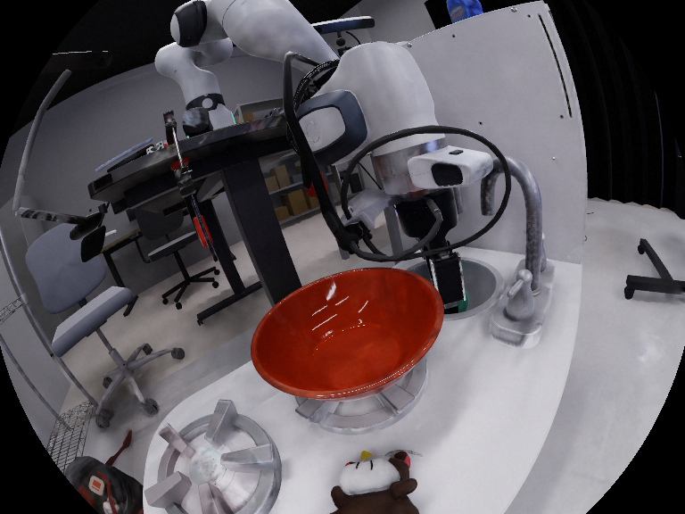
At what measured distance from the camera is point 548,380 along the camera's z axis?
0.14 metres

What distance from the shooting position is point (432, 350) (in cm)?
22.2

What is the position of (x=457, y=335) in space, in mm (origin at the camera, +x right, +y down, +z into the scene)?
(121, 82, 229)

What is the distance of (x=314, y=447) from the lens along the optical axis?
0.506 ft

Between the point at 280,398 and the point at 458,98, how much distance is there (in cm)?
46.0

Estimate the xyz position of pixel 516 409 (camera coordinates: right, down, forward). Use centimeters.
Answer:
(13.6, 11.8, 12.9)

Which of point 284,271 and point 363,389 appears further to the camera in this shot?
point 284,271

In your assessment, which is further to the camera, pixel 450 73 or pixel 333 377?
pixel 450 73

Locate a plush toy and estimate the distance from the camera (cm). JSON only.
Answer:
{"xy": [360, 479], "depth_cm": 9.7}

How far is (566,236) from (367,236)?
30.2 centimetres

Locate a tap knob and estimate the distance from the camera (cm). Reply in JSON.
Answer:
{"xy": [520, 307], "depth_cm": 18.4}

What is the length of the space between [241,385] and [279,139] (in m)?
0.47

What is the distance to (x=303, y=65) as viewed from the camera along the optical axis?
0.31 meters

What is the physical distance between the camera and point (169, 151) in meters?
0.28

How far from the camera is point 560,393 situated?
0.12 metres

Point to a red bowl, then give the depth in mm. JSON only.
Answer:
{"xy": [294, 350], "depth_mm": 218}

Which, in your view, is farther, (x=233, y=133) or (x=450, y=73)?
(x=233, y=133)

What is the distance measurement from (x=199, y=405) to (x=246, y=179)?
40.5 centimetres

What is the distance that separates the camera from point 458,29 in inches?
8.66

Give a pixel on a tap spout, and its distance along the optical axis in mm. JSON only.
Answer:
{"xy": [515, 164], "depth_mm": 190}

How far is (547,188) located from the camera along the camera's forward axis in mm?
249
